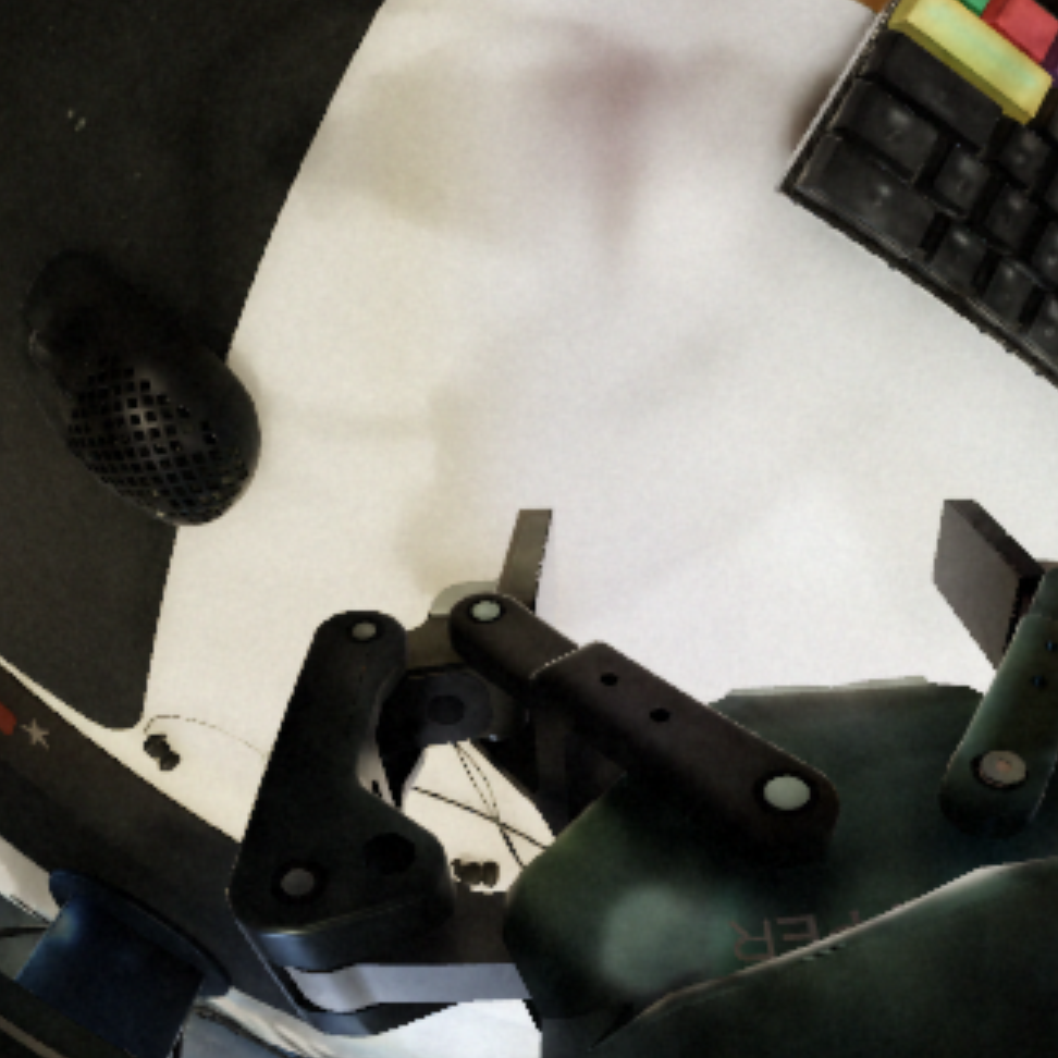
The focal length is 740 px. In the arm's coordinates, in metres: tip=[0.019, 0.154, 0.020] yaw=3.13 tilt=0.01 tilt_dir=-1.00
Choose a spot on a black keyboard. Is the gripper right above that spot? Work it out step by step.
Black keyboard: pixel (1026, 181)
Spot straight below the gripper: (710, 425)
Error right in the image ≈ 0.088 m
Error up in the image ≈ 0.083 m
Image right, in the arm's axes = (cos(yaw), sin(yaw)) = (cos(3.13), sin(3.13)) = (-1.000, 0.012)
Image up, in the arm's axes = (-sin(yaw), cos(yaw)) = (-0.012, -1.000)
Move = error right * image right + error up * image up = 0.088 * (-1.000, 0.012) + 0.083 * (-0.012, -1.000) = (-0.089, -0.082) m
Target = tip + move = (0.019, 0.154) + (-0.089, -0.082) = (-0.070, 0.072) m
Length of the move = sqrt((-0.089)^2 + (-0.082)^2) = 0.121 m
Lined up (within 0.02 m)? 0.121 >= 0.02, so no
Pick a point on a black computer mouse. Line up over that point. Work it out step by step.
Black computer mouse: pixel (135, 429)
Spot straight below the gripper: (710, 425)
Error right in the image ≈ -0.181 m
Error up in the image ≈ 0.012 m
Image right, in the arm's axes = (cos(yaw), sin(yaw)) = (cos(3.13), sin(3.13)) = (-1.000, 0.012)
Image up, in the arm's axes = (-sin(yaw), cos(yaw)) = (-0.012, -1.000)
Move = error right * image right + error up * image up = -0.181 * (-1.000, 0.012) + 0.012 * (-0.012, -1.000) = (0.181, -0.014) m
Target = tip + move = (0.019, 0.154) + (0.181, -0.014) = (0.200, 0.140) m
Length of the move = sqrt(0.181^2 + (-0.014)^2) = 0.182 m
Lined up to begin with (within 0.02 m)? 0.182 >= 0.02, so no
